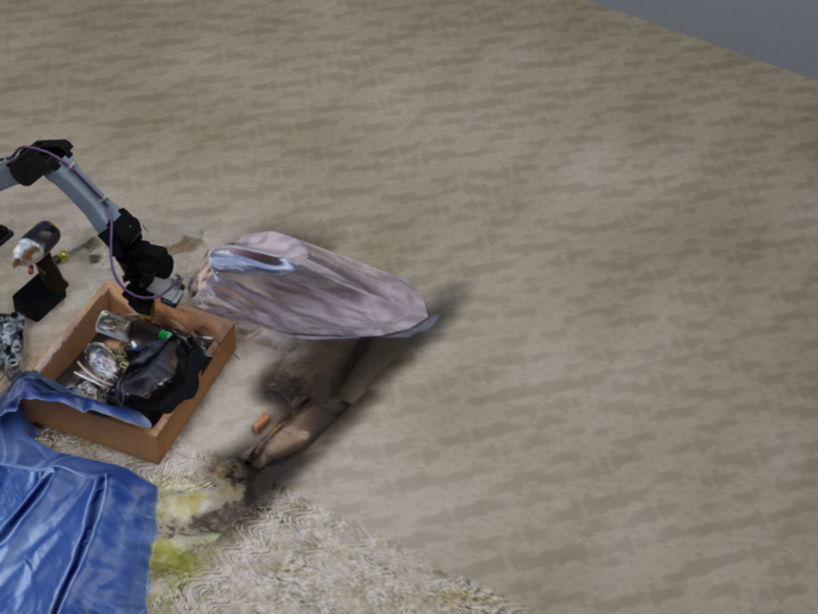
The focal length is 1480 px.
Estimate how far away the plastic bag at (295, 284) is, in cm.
370.0
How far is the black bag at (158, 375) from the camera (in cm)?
330.0
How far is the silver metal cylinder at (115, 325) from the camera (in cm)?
347.8
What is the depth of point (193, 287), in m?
3.690
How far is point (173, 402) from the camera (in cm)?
332.1
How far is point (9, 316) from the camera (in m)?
3.559
